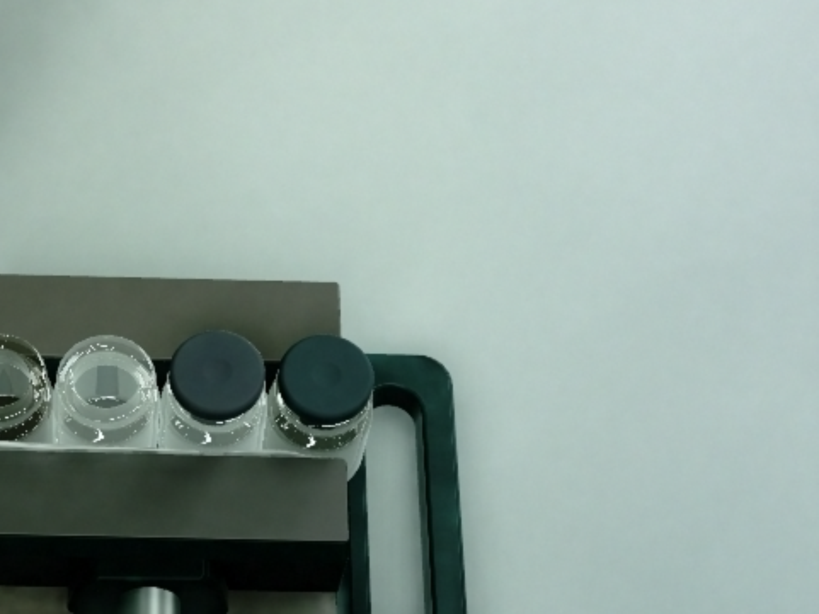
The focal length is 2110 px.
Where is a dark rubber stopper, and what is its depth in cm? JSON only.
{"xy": [217, 369], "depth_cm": 41.2}
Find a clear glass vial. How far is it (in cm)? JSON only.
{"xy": [19, 395], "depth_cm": 44.0}
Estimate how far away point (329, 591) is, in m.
0.42
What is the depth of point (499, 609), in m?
0.45
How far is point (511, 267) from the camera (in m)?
0.50
